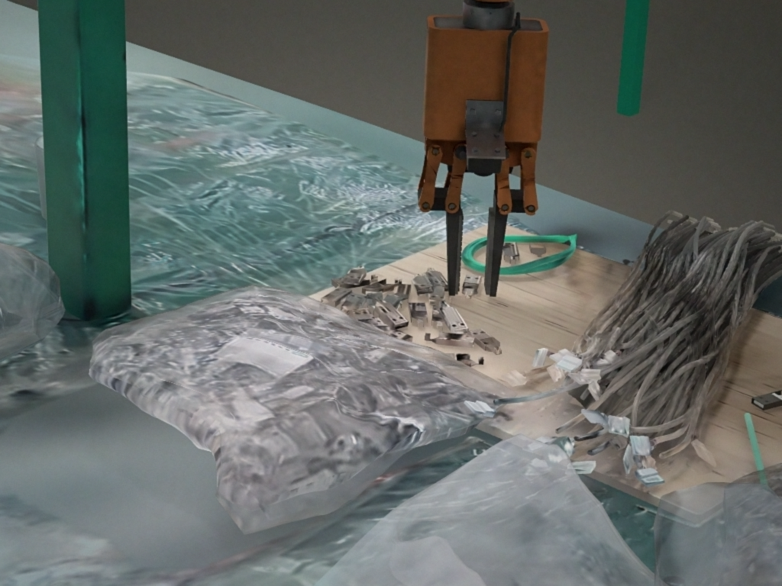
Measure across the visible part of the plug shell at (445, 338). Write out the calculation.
Real size ≈ 3.6 cm
Endpoints: (424, 336), (474, 341)
Size in pixels = √((474 − 424)² + (341 − 336)²) = 50 px
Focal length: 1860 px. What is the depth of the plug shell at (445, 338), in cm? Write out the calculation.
Distance from the camera = focal length × real size / size in pixels = 1860 × 3.6 / 50 = 133.9 cm
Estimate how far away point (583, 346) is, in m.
1.326
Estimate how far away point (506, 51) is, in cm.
130.2
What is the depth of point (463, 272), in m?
1.445
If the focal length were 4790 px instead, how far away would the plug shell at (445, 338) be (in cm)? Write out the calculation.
Distance from the camera = focal length × real size / size in pixels = 4790 × 3.6 / 50 = 344.9 cm
